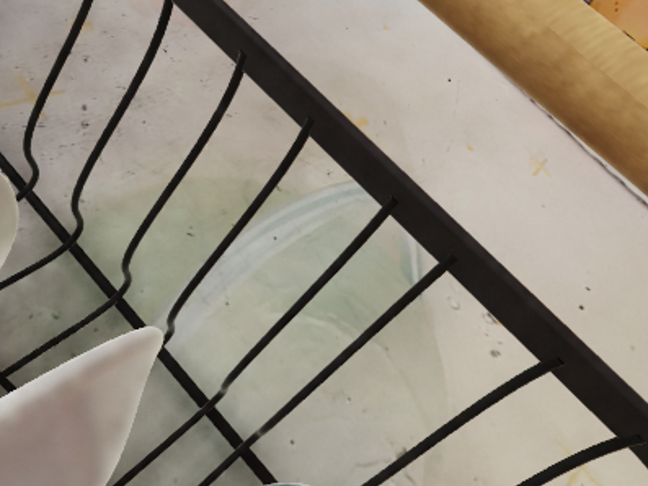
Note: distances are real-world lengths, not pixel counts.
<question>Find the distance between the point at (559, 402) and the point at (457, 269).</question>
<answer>20.4 cm</answer>
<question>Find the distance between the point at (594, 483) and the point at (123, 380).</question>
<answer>26.7 cm</answer>
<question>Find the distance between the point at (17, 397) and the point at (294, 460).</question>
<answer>18.9 cm</answer>
